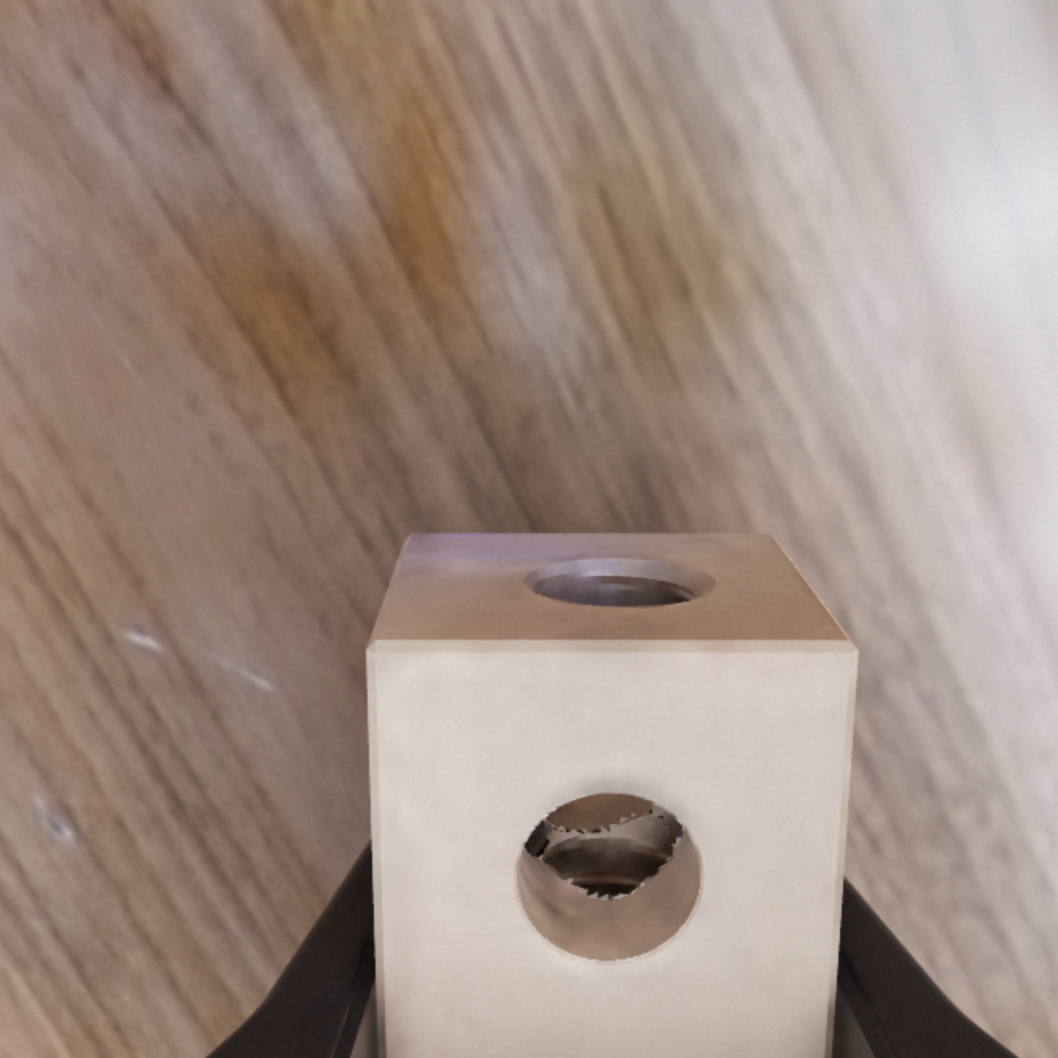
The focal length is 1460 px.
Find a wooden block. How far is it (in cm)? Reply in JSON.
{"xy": [579, 847], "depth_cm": 11.2}
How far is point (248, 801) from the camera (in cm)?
22.0
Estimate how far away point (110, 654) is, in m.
0.218
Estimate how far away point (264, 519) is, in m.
0.207
